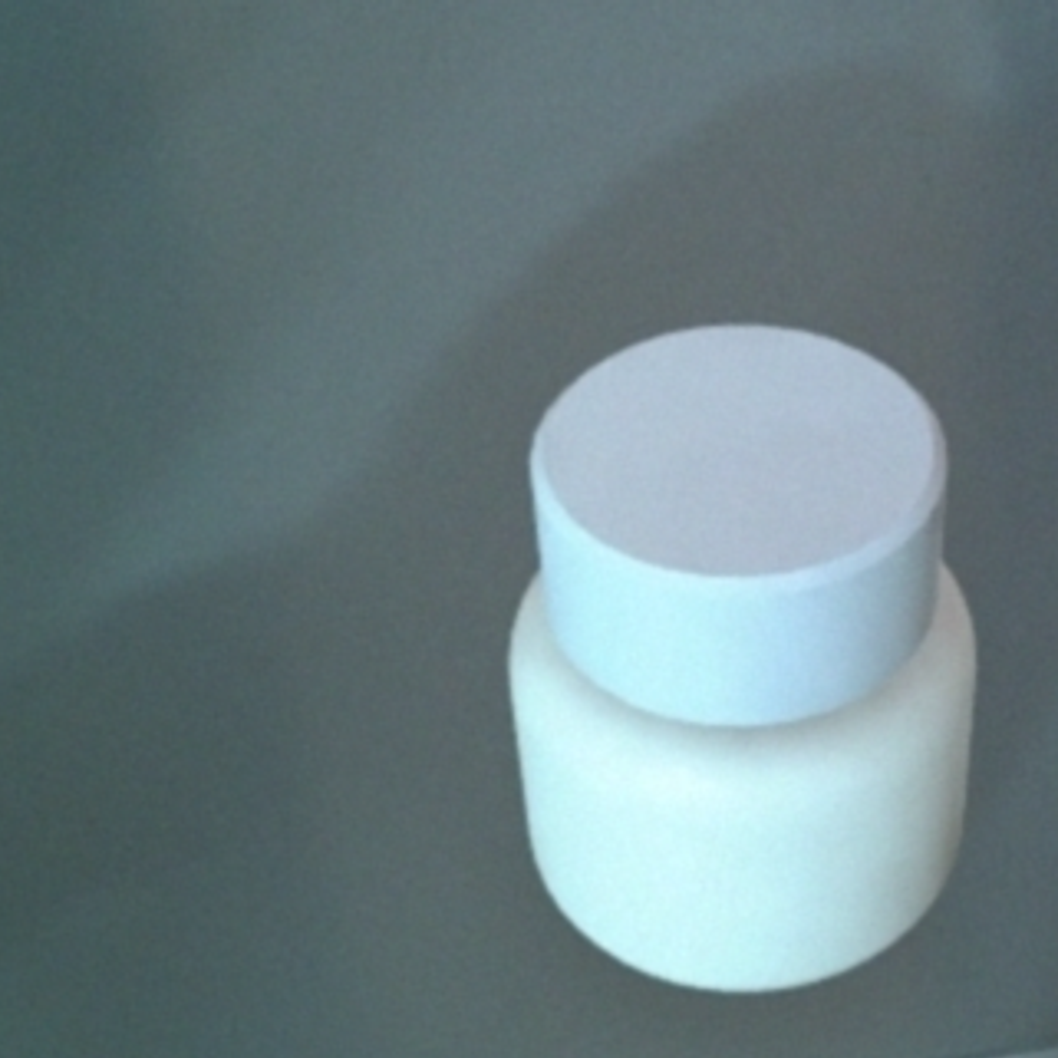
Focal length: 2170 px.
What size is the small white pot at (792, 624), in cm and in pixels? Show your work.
Real size ≈ 5.3 cm
Opposite edges: (743, 327), (743, 992)
Size in pixels = 992 - 327 = 665 px
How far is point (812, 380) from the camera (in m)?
0.167
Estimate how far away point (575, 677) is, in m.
0.166
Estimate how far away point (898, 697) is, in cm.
16.6
